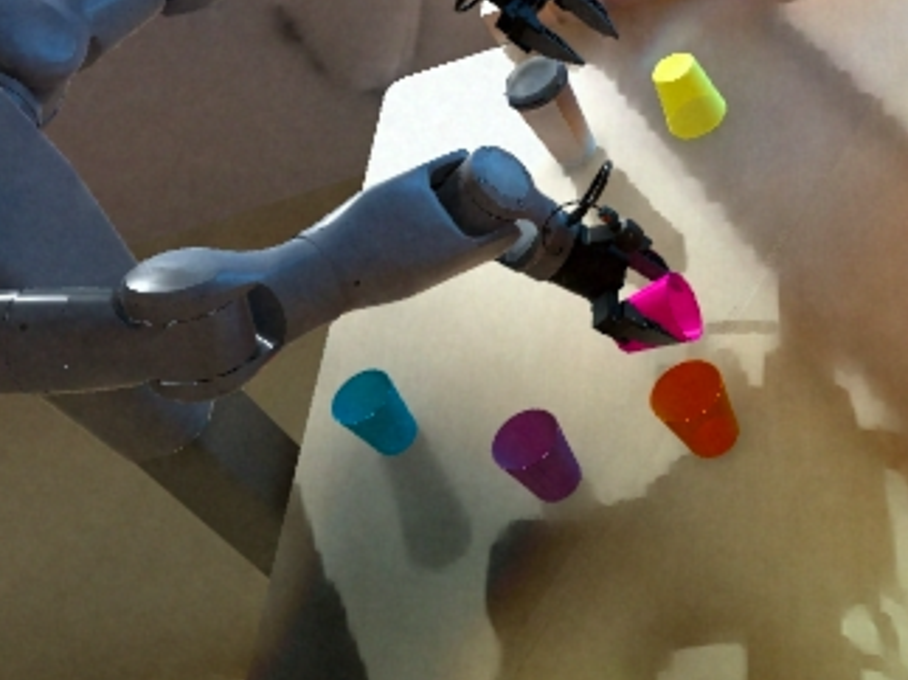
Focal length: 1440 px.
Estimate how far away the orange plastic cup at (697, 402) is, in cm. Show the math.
Real size: about 9.9 cm
Opposite edges: (666, 371), (736, 440)
Apparent size = sqrt((736 - 666)^2 + (440 - 371)^2) = 98 px
Depth = focal length * real size / apparent size = 1440 * 9.9 / 98 = 145.5 cm
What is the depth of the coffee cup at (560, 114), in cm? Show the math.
Real size: about 14.2 cm
Opposite edges: (519, 64), (592, 151)
Apparent size = sqrt((592 - 519)^2 + (151 - 64)^2) = 114 px
Depth = focal length * real size / apparent size = 1440 * 14.2 / 114 = 179.4 cm
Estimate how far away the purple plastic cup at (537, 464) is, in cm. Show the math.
Real size: about 10.1 cm
Opposite edges: (513, 416), (557, 502)
Apparent size = sqrt((557 - 513)^2 + (502 - 416)^2) = 97 px
Depth = focal length * real size / apparent size = 1440 * 10.1 / 97 = 149.9 cm
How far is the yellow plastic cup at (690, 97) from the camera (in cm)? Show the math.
Real size: about 10.2 cm
Opposite edges: (676, 53), (703, 134)
Apparent size = sqrt((703 - 676)^2 + (134 - 53)^2) = 85 px
Depth = focal length * real size / apparent size = 1440 * 10.2 / 85 = 172.8 cm
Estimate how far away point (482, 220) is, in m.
1.38
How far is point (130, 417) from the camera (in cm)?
153.4
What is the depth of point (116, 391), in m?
1.50
